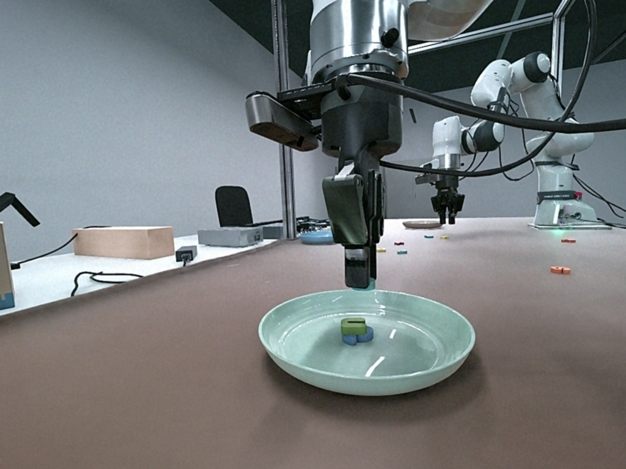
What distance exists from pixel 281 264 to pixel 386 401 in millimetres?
521

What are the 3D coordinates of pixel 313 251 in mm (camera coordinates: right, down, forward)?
(3, 51, 884)

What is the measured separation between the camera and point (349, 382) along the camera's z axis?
195mm

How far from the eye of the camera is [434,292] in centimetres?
45.0

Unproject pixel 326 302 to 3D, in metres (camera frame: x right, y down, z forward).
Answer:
(0.018, 0.088, 0.375)

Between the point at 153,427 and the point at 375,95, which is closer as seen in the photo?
the point at 153,427

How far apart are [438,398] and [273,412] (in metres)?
0.119

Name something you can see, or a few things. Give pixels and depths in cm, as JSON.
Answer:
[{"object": "blue letter", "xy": [353, 341], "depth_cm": 27.9}, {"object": "blue plate", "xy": [315, 236], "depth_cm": 117.8}, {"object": "green plate", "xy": [413, 345], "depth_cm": 27.8}]

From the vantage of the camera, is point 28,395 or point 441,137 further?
point 441,137

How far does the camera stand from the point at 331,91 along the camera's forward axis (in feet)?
0.816

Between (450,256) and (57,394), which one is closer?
(57,394)

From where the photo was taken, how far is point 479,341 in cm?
29.4

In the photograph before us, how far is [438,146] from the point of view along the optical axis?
99.1 centimetres

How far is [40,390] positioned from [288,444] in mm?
221

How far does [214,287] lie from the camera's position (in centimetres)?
53.2

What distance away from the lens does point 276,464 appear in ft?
0.539

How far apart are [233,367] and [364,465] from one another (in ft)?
0.474

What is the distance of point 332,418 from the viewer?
0.198 metres
